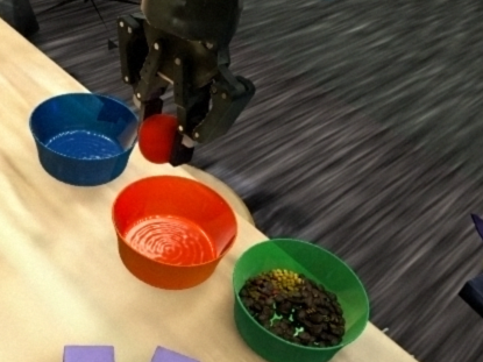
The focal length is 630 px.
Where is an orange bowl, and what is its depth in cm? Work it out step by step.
Pixel: (201, 227)
Edges: (116, 232), (237, 232)
Apparent size = 237 - 116 = 121 px
Real size ≈ 11.8 cm
Depth = focal length × real size / apparent size = 630 × 11.8 / 121 = 61.4 cm
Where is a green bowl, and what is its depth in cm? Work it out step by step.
Pixel: (270, 346)
Edges: (251, 246), (336, 353)
Apparent size = √((336 - 251)² + (353 - 246)²) = 137 px
Real size ≈ 12.1 cm
Depth = focal length × real size / apparent size = 630 × 12.1 / 137 = 55.6 cm
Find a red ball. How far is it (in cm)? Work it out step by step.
Pixel: (155, 147)
Edges: (149, 161), (161, 114)
Apparent size = √((161 - 149)² + (161 - 114)²) = 49 px
Real size ≈ 4.2 cm
Depth = focal length × real size / apparent size = 630 × 4.2 / 49 = 54.0 cm
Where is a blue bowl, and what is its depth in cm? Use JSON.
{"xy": [90, 155], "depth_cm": 71.4}
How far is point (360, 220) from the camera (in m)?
2.198
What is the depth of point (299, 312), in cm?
56.4
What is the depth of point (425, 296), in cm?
196.9
